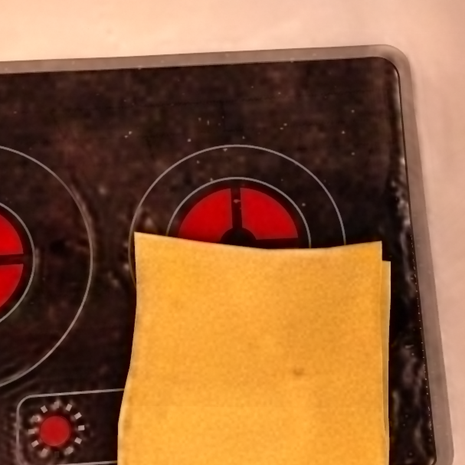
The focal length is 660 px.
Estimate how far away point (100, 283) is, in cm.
27.7
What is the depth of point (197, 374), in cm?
26.3
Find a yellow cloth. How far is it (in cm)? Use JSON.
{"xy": [260, 409], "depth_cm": 26.1}
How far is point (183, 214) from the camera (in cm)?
28.4
